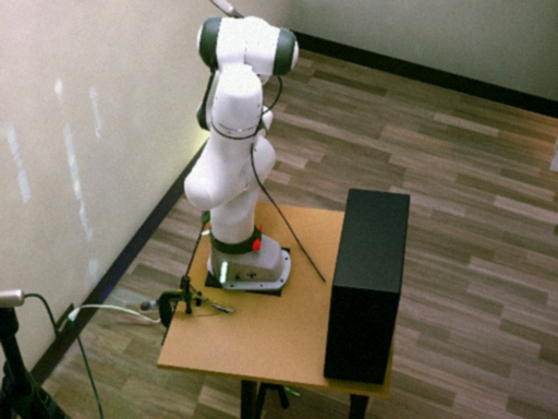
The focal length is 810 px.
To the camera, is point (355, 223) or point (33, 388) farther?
point (355, 223)

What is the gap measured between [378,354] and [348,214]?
32.4cm

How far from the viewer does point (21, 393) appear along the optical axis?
58.27 inches

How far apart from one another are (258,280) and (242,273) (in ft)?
0.17

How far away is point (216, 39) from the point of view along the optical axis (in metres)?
1.72

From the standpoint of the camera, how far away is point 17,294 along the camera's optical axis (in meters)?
1.30

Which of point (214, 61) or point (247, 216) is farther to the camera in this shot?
point (247, 216)

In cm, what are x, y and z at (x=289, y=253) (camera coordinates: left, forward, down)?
(-2.8, 222.0, 12.1)

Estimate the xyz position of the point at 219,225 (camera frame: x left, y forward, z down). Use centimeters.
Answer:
(14.8, 201.7, 3.9)

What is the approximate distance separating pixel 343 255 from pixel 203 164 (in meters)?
0.39

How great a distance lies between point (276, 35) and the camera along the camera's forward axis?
1728mm

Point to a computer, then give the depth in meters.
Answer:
(350, 313), 1.757 meters

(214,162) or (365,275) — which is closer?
(365,275)

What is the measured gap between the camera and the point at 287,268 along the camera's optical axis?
2.17m

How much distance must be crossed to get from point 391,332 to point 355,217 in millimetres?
269

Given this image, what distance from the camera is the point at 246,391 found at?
2189mm

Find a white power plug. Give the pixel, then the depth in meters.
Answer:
(74, 312), 2.840 meters

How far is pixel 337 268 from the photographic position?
173.5 centimetres

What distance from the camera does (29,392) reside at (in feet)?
4.87
